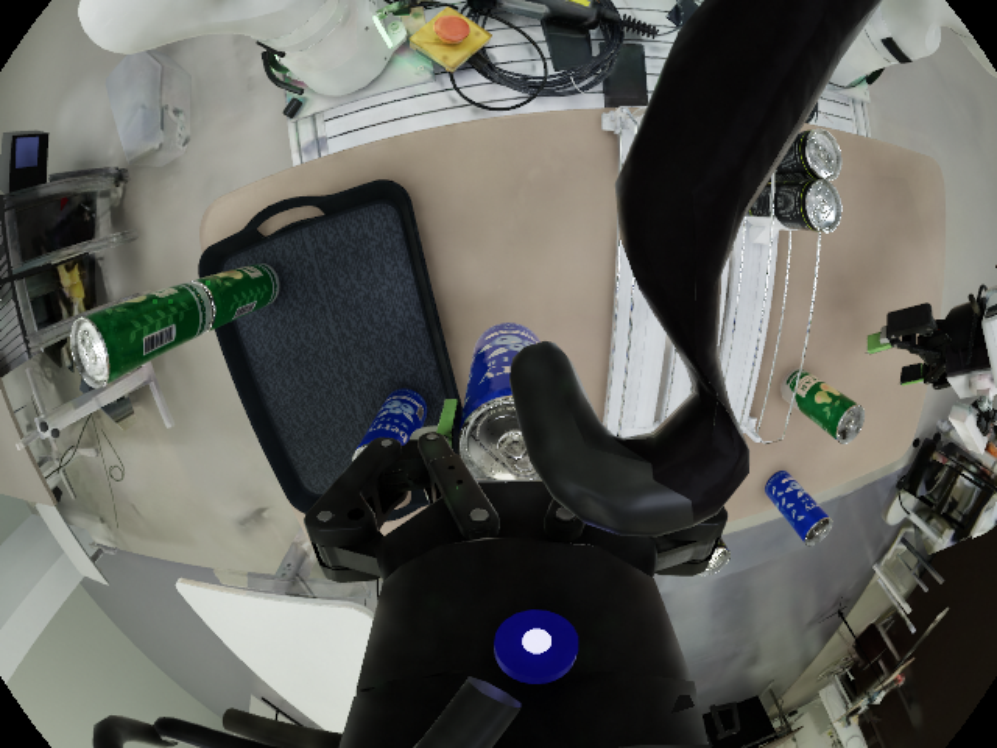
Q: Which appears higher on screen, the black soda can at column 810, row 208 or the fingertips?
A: The black soda can at column 810, row 208 is higher in the photo.
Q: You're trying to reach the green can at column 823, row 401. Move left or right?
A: The green can at column 823, row 401? right.
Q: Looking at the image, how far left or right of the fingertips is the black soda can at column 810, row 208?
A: Approximately 28 centimetres to the right.
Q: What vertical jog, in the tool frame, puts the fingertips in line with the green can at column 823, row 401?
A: It's 7 centimetres down.
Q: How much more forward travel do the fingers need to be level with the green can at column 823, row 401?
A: The green can at column 823, row 401: 15 centimetres.
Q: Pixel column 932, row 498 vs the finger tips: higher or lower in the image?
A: Pixel column 932, row 498 is lower in the image.
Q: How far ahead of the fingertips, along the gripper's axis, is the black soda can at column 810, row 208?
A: It's 12 centimetres.
